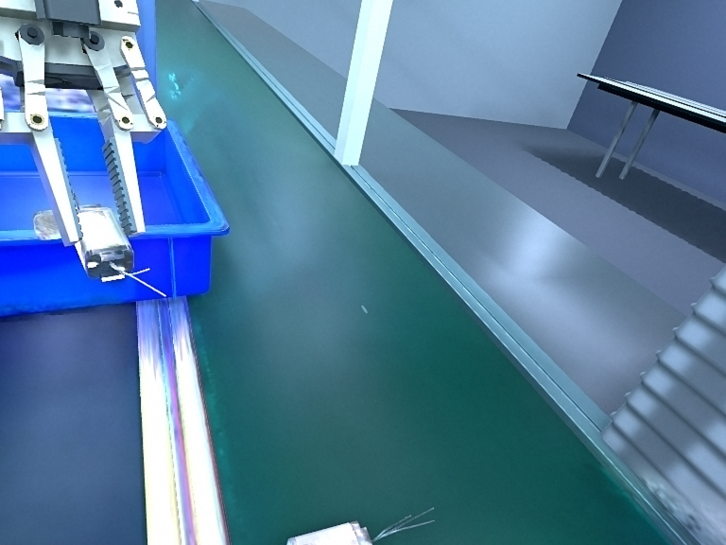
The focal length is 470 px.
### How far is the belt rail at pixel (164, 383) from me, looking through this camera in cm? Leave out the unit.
34.2

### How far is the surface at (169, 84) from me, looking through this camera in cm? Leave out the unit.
104.5

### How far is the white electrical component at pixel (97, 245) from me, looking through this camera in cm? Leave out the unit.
26.2

